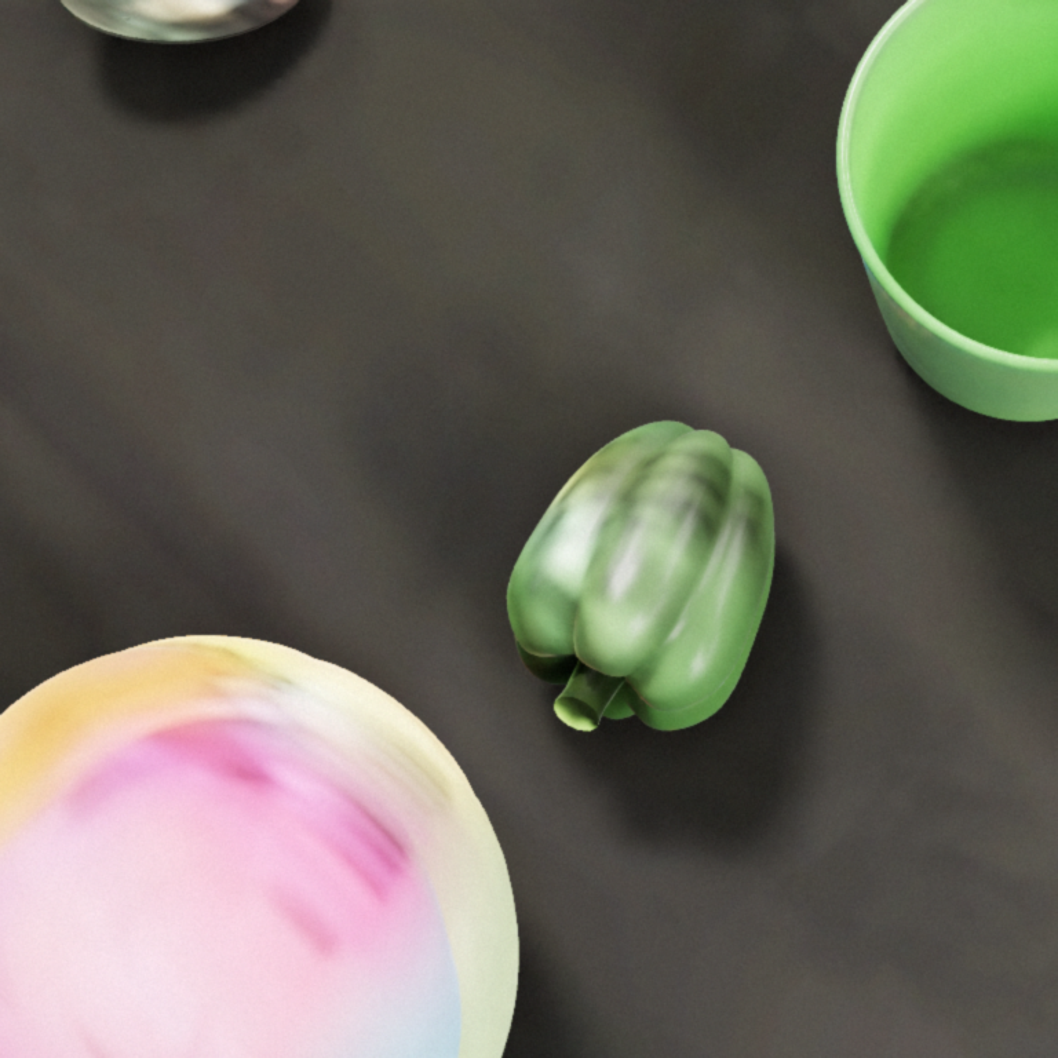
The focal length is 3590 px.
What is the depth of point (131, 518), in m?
0.689
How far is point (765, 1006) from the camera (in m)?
0.663
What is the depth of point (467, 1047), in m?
0.597
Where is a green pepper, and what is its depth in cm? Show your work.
Position in the image: (628, 583)
Opposite edges: (592, 729), (692, 428)
Apparent span = sqrt((692 - 592)^2 + (729 - 428)^2) = 317 px
Physical span ≈ 5.8 cm
Distance from the camera = focal length * physical span / apparent span = 3590 * 5.8 / 317 = 65.7 cm
